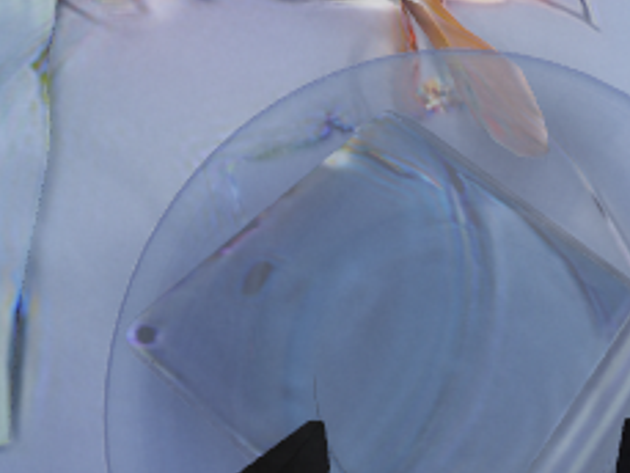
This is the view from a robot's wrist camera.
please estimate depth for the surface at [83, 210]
About 304 mm.
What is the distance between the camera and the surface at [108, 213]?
About 302 mm.
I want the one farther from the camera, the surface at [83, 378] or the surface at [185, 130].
The surface at [185, 130].
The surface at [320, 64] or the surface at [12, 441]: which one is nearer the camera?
The surface at [12, 441].
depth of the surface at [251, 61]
About 338 mm.
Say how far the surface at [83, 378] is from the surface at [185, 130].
About 125 mm.
